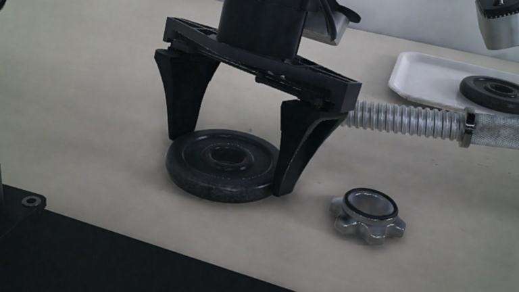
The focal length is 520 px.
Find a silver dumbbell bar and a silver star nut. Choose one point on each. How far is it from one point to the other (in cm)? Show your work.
Silver dumbbell bar: at (466, 132), depth: about 40.4 cm
Silver star nut: at (373, 224), depth: about 34.0 cm
Difference across the image: about 10.7 cm
Depth difference = 40.4 - 34.0 = 6.4 cm
Total distance = sqrt(difference across the image^2 + depth difference^2) = sqrt(10.7^2 + 6.4^2) = 12.5 cm
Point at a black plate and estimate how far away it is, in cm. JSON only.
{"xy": [205, 149], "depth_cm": 39.6}
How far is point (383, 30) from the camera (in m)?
0.862
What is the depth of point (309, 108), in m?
0.327
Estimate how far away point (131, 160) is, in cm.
39.4
